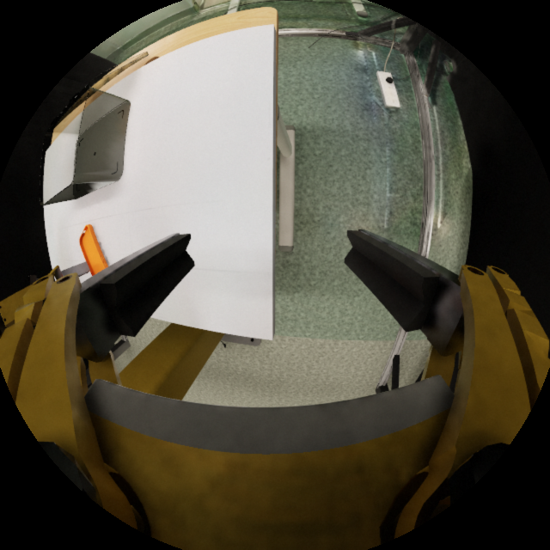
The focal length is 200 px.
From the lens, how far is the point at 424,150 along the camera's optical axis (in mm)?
580

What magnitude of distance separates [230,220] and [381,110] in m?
0.92

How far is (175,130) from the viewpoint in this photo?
20.5 centimetres

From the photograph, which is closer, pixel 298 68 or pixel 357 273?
pixel 357 273

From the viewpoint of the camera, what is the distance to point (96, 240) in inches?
11.31

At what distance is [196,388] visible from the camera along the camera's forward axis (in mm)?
1383

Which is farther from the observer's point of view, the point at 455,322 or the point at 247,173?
the point at 247,173

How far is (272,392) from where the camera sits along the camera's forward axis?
3.995 ft

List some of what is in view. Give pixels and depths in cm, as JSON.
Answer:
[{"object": "white power strip", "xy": [382, 80], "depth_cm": 49.4}, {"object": "transparent grey box", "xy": [88, 174], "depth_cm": 17.0}]

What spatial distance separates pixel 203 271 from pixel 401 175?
879 mm

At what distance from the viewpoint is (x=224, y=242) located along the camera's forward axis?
0.25m

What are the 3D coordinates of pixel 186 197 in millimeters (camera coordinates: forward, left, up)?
(236, 118, 104)

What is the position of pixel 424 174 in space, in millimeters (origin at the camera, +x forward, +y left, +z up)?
(634, -662, 444)

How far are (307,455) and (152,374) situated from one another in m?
0.63

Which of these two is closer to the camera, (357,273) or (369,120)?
(357,273)

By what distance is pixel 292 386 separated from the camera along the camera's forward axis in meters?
1.16

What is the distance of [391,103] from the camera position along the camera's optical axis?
1.755ft

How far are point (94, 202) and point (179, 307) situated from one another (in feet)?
0.94
